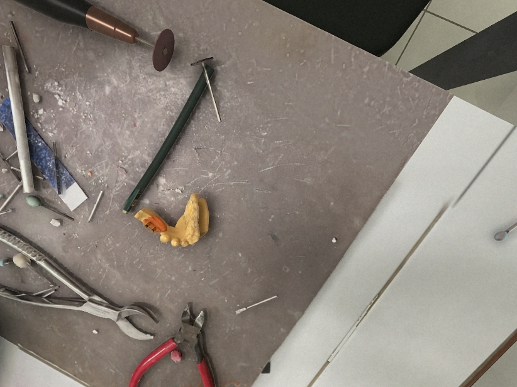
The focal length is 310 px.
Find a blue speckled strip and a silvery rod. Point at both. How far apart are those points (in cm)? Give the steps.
Blue speckled strip: at (46, 166), depth ≈ 26.9 cm
Silvery rod: at (17, 111), depth ≈ 25.1 cm
Difference across the image ≈ 4.3 cm
Depth difference = 26.9 - 25.1 = 1.8 cm
Total distance = √(difference across the image² + depth difference²) = √(4.3² + 1.8²) = 4.7 cm
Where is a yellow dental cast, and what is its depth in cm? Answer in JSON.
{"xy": [185, 235], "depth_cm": 24.7}
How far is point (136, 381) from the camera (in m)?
0.31
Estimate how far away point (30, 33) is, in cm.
24.2
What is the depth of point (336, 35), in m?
0.40
